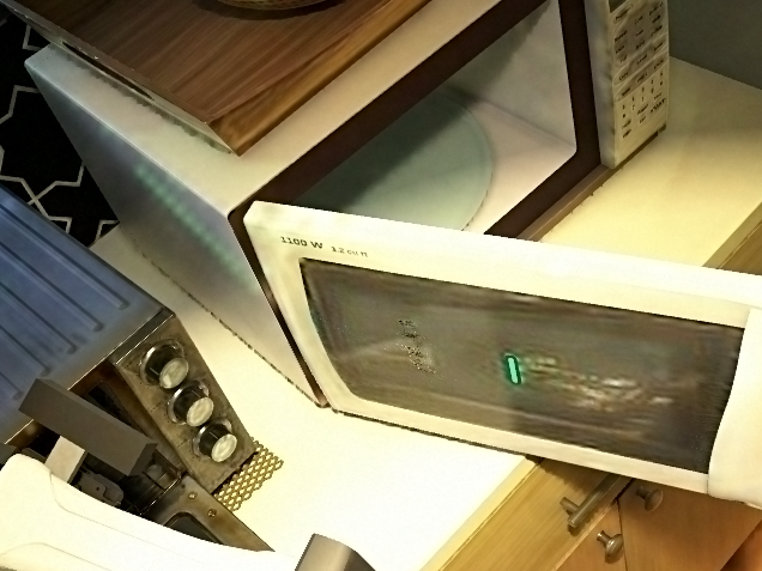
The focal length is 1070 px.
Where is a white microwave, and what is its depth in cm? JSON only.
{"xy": [364, 280], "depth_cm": 86.2}
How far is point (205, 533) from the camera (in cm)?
98.3
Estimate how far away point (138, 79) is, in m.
0.90
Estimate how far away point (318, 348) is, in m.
0.98
